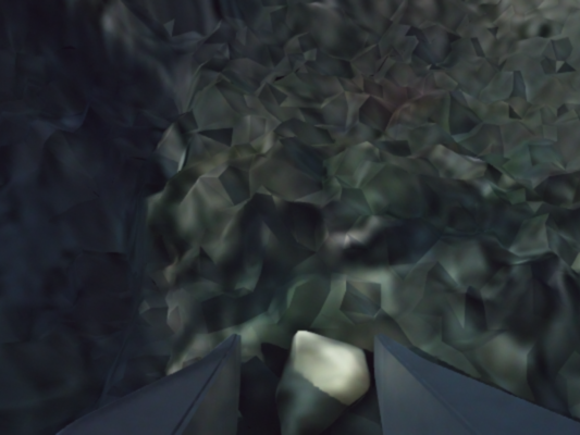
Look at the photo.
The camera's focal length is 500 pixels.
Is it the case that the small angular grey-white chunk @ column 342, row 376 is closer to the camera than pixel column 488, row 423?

No.

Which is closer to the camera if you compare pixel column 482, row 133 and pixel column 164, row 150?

Pixel column 164, row 150.

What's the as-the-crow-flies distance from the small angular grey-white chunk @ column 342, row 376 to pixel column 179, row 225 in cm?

~8.7 centimetres.

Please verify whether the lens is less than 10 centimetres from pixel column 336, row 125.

No.

